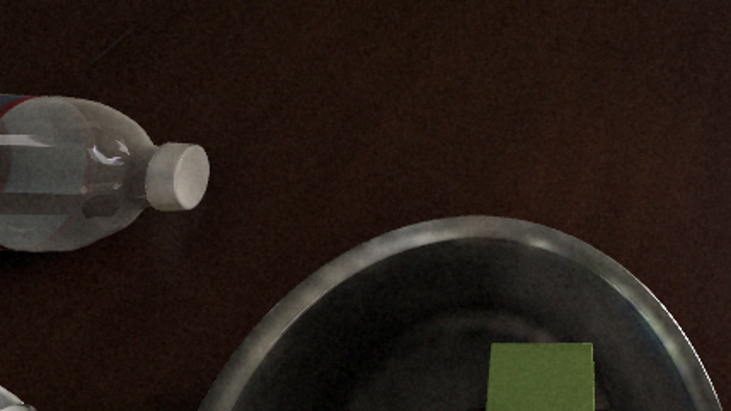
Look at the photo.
the spot at pixel (x=149, y=321) camera range - 27.9 cm
the spot at pixel (x=416, y=94) z distance from camera - 31.3 cm
nearer of the spot at pixel (x=184, y=324) and the spot at pixel (x=495, y=362) - The spot at pixel (x=495, y=362)
sensor-to-spot at pixel (x=433, y=138) distance - 29.8 cm
lens-to-spot at pixel (x=471, y=336) distance - 24.5 cm
